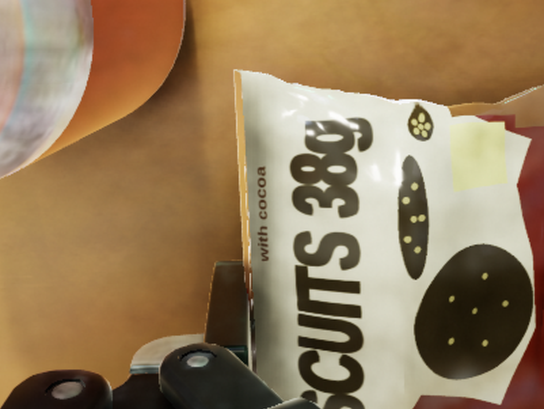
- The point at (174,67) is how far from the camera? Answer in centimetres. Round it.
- Roughly 18 centimetres.
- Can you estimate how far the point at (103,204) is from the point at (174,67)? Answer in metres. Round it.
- Close to 0.04 metres.
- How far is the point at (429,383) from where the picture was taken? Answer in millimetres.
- I'd say 146 millimetres.
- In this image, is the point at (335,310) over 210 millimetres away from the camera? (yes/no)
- No.
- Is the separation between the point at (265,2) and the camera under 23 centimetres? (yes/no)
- Yes.
